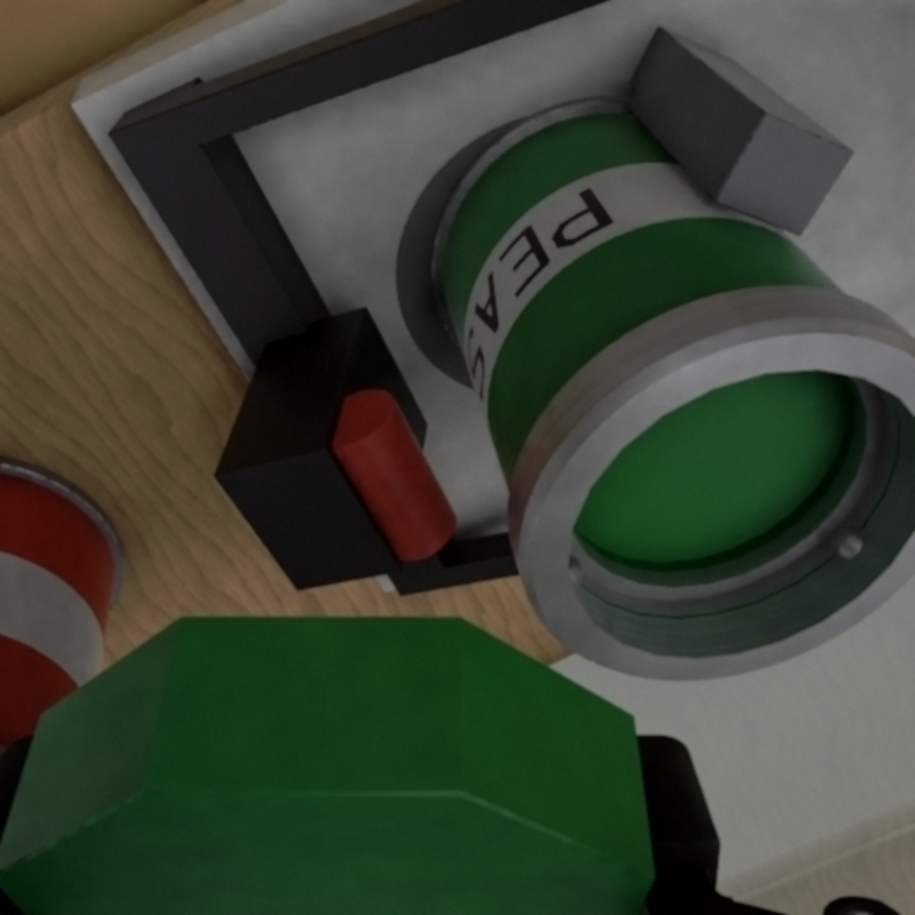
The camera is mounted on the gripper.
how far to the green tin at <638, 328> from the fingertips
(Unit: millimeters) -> 63
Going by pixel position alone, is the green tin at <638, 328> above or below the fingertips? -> above
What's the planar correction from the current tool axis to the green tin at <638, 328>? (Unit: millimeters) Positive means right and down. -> (31, -54)
